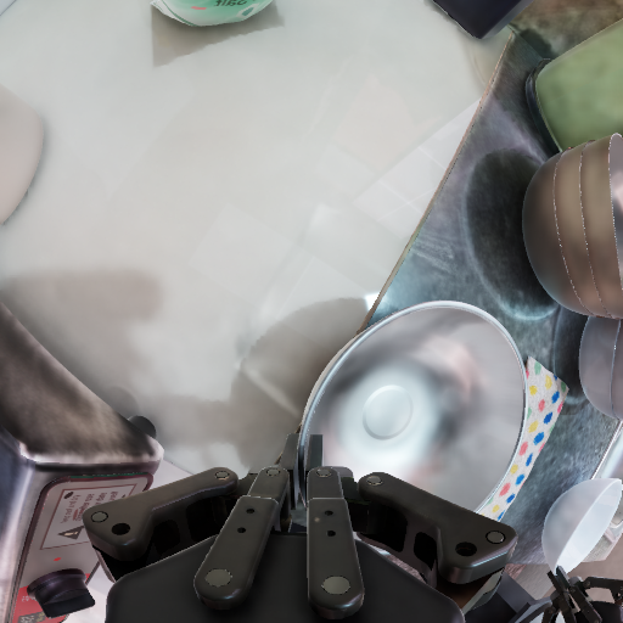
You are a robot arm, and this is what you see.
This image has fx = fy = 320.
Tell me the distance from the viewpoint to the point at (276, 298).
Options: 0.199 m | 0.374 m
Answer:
0.199 m
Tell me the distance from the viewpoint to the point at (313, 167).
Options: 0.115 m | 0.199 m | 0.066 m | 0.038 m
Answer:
0.199 m
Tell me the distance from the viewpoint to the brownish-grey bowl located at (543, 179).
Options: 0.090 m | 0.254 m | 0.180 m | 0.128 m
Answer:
0.180 m
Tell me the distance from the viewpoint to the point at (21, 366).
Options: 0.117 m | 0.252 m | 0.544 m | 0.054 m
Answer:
0.117 m
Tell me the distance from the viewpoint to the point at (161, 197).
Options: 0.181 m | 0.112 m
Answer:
0.181 m
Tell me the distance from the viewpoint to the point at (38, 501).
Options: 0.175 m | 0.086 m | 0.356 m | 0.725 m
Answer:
0.086 m
